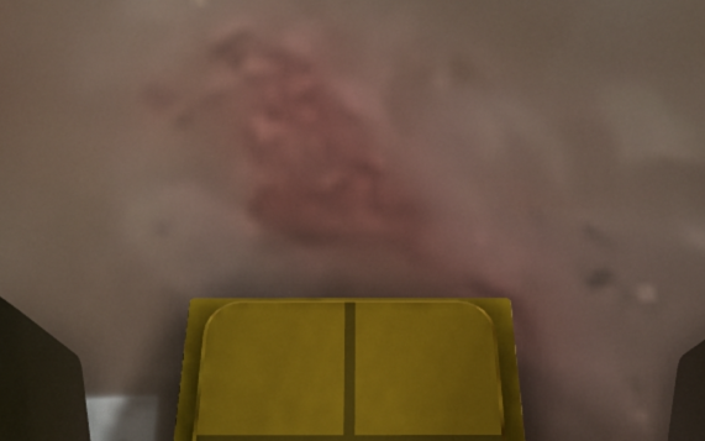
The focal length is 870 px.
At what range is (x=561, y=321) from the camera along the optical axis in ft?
0.347

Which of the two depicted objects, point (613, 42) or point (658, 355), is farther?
point (613, 42)

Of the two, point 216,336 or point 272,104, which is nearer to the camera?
point 216,336

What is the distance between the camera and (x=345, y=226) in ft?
0.370

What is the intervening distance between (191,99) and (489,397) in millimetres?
68

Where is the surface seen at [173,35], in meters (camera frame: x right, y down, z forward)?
(-0.027, -0.028, 0.131)

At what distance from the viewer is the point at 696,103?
0.123 metres

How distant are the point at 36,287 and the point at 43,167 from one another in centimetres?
1.8

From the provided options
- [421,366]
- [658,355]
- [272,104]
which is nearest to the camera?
[421,366]

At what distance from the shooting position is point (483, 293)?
108 mm

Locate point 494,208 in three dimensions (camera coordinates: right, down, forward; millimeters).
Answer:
(19, -2, 114)

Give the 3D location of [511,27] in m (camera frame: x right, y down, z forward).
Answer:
(0.024, -0.029, 0.131)

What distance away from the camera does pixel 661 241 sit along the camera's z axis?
111mm

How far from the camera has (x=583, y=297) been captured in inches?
4.23

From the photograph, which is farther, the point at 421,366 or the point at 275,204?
the point at 275,204

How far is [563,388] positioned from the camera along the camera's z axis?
0.101m

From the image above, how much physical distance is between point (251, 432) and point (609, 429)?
45mm

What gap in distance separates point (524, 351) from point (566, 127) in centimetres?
3.5

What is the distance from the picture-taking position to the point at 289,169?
4.63 inches

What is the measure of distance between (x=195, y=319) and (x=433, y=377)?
24 mm

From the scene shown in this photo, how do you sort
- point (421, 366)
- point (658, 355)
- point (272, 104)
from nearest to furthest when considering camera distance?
point (421, 366) → point (658, 355) → point (272, 104)

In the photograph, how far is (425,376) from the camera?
77 millimetres
